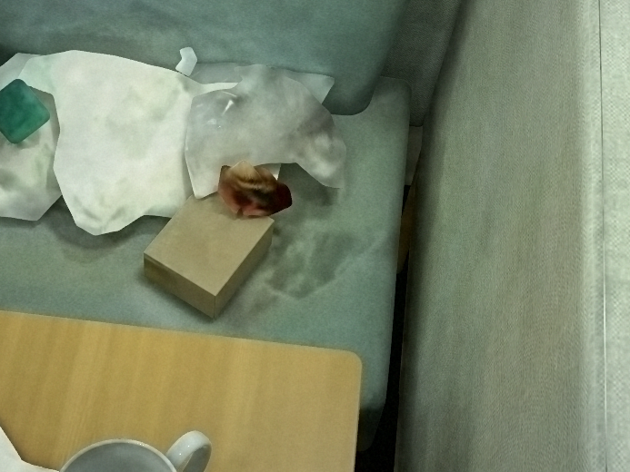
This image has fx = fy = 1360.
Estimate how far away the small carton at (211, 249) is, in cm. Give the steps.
Physical size ≈ 10.5 cm
Edges: (171, 219), (246, 276)
Apparent size = √((246 − 171)² + (276 − 219)²) = 94 px
Depth = focal length × physical size ÷ apparent size = 1360 × 10.5 ÷ 94 = 151.9 cm
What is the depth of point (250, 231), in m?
1.491
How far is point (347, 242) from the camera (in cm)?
157.6
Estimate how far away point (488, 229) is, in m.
1.209
